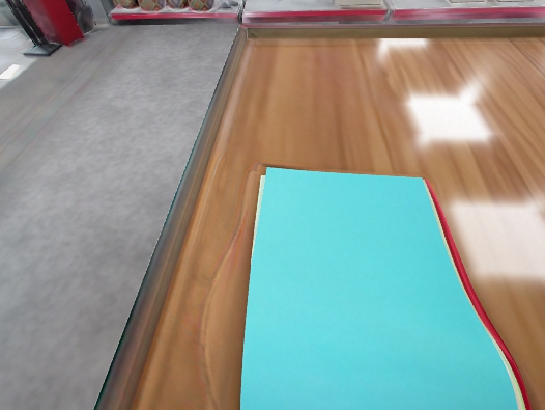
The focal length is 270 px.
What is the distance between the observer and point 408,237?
321 mm

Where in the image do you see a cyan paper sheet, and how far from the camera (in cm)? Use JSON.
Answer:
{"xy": [383, 320], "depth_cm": 24.8}

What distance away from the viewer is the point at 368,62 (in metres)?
0.581

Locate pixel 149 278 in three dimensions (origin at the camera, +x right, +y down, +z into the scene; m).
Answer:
(-0.128, 0.077, 0.269)

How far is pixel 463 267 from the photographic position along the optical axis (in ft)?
0.984

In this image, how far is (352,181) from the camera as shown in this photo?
37.9 centimetres

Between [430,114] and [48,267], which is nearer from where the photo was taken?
[430,114]

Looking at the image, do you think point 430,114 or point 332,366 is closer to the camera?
point 332,366

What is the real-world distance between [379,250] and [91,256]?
1.121m

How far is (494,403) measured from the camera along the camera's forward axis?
0.697 feet

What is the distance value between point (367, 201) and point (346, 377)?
20.8 centimetres

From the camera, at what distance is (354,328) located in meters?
0.242

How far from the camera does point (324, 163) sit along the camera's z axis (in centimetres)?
40.3

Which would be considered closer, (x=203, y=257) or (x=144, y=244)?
(x=203, y=257)

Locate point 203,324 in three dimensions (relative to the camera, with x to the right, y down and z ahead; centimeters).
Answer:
(-7.1, 12.2, 26.7)

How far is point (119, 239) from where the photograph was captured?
3.521ft

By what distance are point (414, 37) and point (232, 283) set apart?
69.9 cm

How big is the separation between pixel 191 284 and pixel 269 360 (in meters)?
0.119
